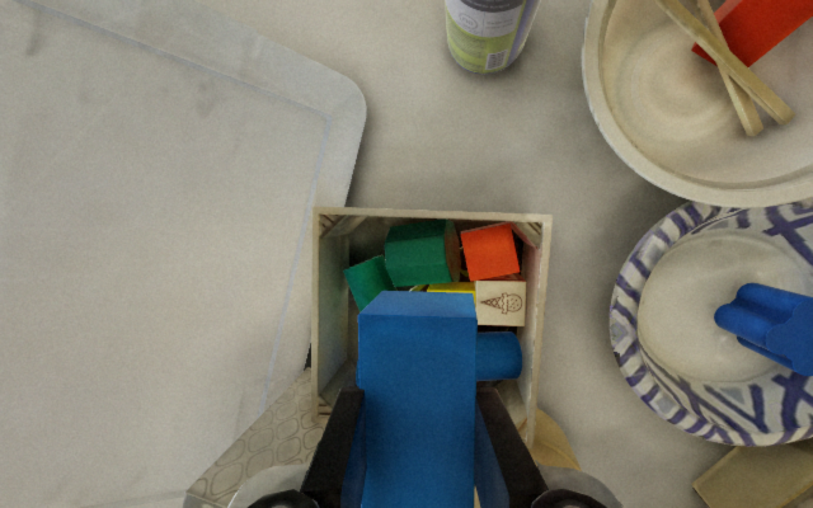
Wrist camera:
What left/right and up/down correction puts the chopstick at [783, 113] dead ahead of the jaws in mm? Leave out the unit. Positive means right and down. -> (+207, -107)
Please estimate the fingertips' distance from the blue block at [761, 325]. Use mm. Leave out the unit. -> 219
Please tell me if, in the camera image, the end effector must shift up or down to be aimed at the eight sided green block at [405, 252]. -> up
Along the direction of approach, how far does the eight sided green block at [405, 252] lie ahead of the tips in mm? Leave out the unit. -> 126
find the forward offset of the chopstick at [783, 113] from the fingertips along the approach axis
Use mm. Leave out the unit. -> 121
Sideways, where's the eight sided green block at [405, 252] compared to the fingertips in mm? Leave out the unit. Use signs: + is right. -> -3
